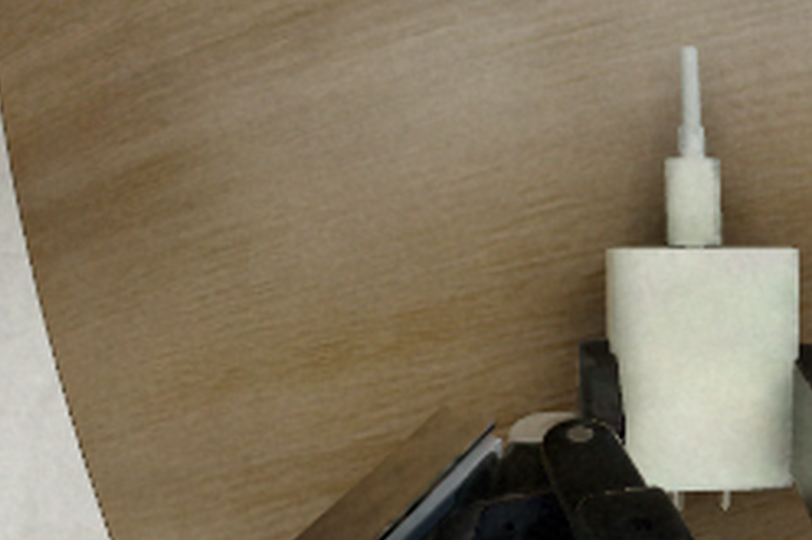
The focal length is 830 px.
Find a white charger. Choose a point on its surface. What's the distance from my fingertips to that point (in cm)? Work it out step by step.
Where the fingertips would meet: at (695, 379), depth ≈ 17.1 cm
White charger: at (728, 384), depth ≈ 15.6 cm
Ahead = object depth − fingertip depth = 15.6 − 17.1 = -1.5 cm
Right of the fingertips ≈ 0.3 cm
Down from the fingertips ≈ 0.1 cm
Distance = √(ahead² + right² + down²) = √((-1.5)² + 0.3² + 0.1²) = 1.5 cm
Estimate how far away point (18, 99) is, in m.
0.19
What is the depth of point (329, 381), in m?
0.19
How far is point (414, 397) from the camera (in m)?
0.19
